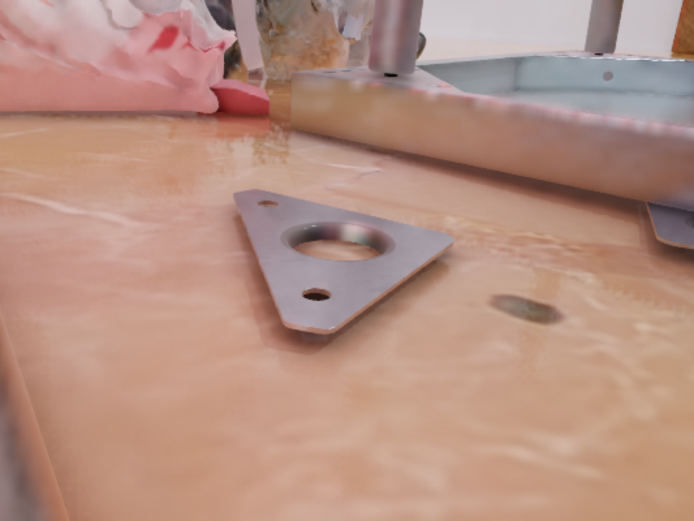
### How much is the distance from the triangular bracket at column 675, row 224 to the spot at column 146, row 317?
Approximately 0.234 metres

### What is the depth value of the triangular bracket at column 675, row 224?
Approximately 0.308 metres

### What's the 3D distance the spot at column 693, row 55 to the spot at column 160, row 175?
Approximately 1.491 metres

